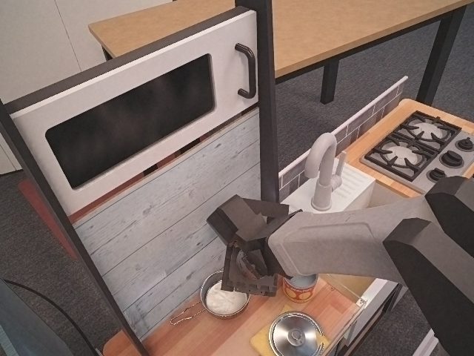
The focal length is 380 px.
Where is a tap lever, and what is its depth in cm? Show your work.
Location: (338, 178)
Endpoints: (336, 183), (341, 153)
Apparent size = √((341 - 336)² + (183 - 153)²) = 30 px
Real size ≈ 7.0 cm
Distance from the camera = focal length · real size / apparent size = 380 · 7.0 / 30 = 88.7 cm
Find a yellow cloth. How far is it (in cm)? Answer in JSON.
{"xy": [262, 338], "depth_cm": 66.5}
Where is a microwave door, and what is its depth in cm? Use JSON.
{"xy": [143, 96], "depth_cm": 43.0}
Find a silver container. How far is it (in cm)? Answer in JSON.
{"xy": [235, 300], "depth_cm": 72.3}
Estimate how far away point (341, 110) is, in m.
2.053
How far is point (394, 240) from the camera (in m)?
0.261
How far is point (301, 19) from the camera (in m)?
1.191
